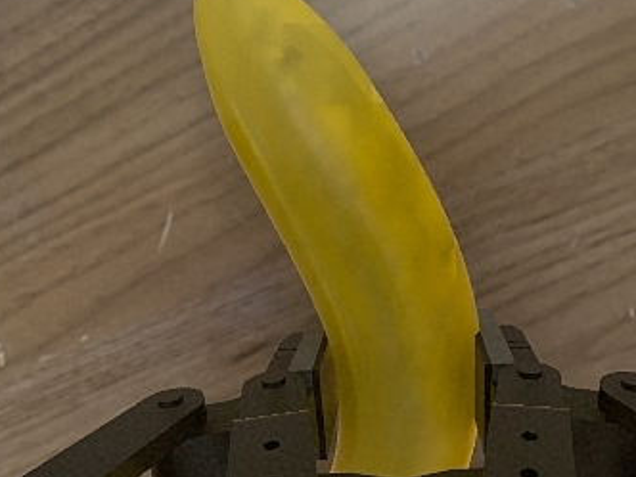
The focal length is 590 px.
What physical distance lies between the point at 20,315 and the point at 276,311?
84 millimetres

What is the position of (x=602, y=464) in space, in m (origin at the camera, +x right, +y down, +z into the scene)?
(0.053, 0.042, 0.099)

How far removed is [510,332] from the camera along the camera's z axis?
5.54 inches

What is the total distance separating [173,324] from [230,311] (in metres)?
0.020

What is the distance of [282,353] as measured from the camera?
5.59 inches

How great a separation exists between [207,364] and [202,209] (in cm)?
5.3

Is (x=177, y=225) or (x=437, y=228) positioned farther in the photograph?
(x=177, y=225)

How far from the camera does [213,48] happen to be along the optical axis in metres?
0.126

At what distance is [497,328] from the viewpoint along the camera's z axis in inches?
5.28

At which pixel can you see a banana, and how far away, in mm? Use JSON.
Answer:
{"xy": [386, 315], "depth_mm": 122}

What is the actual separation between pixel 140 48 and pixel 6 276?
0.280 feet

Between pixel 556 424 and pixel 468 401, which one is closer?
pixel 556 424

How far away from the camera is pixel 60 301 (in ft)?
0.671

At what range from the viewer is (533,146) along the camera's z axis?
172mm

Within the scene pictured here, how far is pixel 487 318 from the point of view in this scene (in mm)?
140

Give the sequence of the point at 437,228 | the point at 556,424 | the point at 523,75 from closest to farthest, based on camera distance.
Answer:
1. the point at 556,424
2. the point at 437,228
3. the point at 523,75

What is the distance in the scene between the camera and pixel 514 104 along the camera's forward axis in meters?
0.170

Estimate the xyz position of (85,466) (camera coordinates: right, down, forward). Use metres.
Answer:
(-0.035, 0.036, 0.095)
